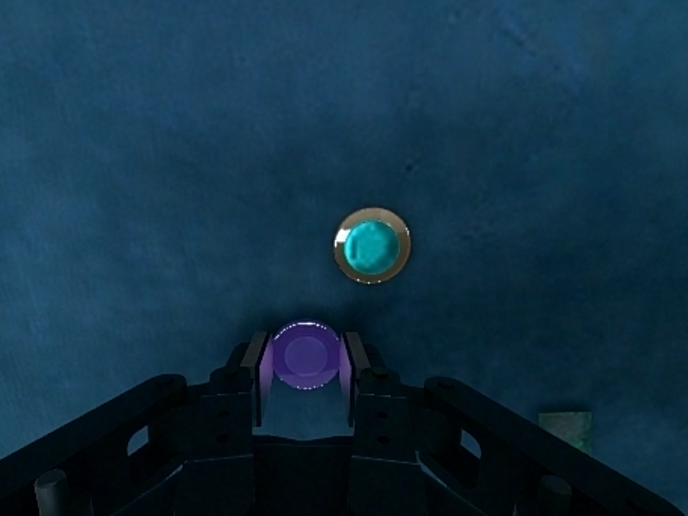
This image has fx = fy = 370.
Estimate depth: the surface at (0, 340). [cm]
Around 14.6 centimeters.
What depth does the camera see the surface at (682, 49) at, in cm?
The depth is 15.6 centimeters.
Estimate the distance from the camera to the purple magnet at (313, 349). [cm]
It's about 14.9 centimeters away.
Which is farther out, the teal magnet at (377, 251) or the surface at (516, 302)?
The more distant is the surface at (516, 302).
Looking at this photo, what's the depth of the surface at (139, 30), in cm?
Its depth is about 13.6 centimeters.
